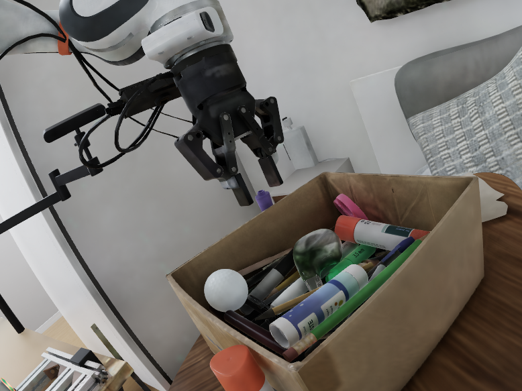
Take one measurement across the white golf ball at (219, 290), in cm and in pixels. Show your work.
Physical size: about 4.2 cm
Opposite edges: (203, 290), (248, 290)
Size in the image = 248 - 203 = 45 px
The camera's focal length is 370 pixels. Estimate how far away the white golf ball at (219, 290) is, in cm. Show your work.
Depth = focal length * physical size / size in the image = 370 * 4.2 / 45 = 34.5 cm
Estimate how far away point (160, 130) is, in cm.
174.9
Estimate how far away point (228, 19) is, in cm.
180.6
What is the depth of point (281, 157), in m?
2.029
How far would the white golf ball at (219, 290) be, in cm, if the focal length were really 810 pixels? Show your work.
Depth = focal length * physical size / size in the image = 810 * 4.2 / 45 = 75.6 cm
